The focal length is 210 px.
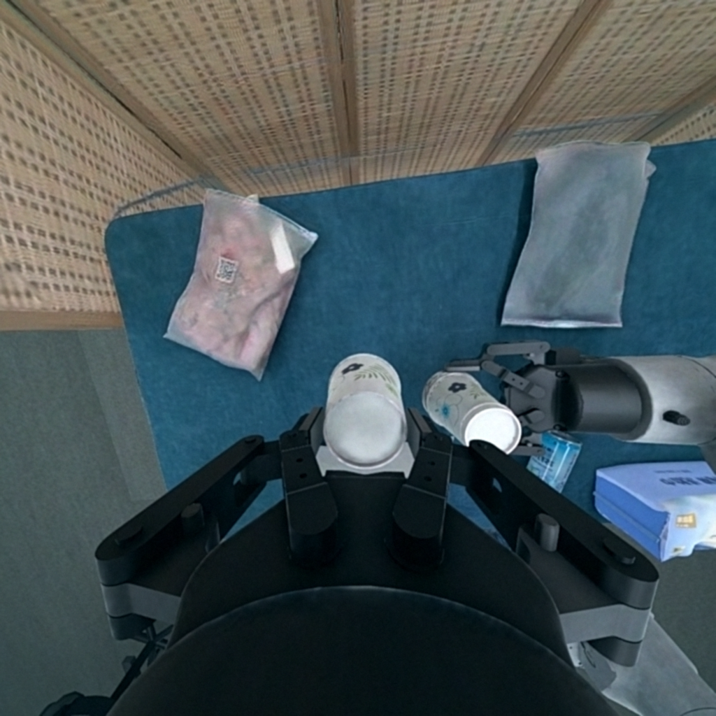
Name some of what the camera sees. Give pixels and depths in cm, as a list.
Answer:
- frosted zip bag [211,312]: 34.5 cm
- frosted plastic bag [580,203]: 31.1 cm
- paper cup [446,394]: 23.7 cm
- stacked white paper cups [360,391]: 12.8 cm

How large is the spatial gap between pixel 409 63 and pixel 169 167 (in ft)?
2.153

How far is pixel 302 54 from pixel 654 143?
1.142 m

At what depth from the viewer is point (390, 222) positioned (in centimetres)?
36.7

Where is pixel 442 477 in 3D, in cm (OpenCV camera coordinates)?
(2.8, 4.0, 7.1)

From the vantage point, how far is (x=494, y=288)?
1.243ft

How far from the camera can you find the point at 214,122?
54.1 cm

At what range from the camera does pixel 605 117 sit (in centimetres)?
65.3

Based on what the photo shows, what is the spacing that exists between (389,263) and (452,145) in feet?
2.215

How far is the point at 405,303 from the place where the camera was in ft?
1.274

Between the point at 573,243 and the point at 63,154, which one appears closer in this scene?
the point at 573,243

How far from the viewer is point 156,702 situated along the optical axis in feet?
0.066

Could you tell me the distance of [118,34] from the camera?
37.3cm

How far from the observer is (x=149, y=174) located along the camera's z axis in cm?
52.7

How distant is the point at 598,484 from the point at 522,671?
659 mm

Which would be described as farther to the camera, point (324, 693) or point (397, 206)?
point (397, 206)

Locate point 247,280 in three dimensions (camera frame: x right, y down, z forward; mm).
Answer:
(-177, -123, 340)

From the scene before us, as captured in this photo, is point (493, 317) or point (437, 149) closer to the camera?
point (493, 317)
